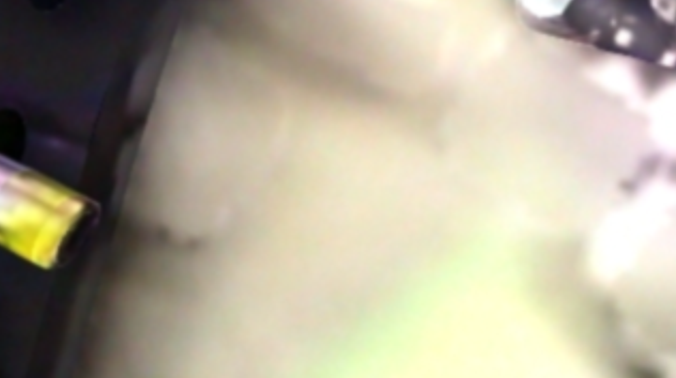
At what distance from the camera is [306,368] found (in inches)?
7.30

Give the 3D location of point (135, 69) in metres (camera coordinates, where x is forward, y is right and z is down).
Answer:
(0.180, -0.039, -0.023)

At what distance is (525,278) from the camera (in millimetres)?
174

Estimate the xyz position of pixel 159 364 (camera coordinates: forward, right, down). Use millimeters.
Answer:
(194, -39, 40)

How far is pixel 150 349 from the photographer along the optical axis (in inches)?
7.64

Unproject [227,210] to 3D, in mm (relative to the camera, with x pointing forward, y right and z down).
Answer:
(190, -23, 5)

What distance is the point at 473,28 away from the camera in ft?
0.58

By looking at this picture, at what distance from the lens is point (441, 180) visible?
17.8 centimetres

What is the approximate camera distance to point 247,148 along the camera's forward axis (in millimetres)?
189

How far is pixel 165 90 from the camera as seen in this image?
0.19 metres

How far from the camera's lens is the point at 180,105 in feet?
0.63

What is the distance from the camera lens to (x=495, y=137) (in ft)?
0.57

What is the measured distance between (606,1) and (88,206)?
109mm
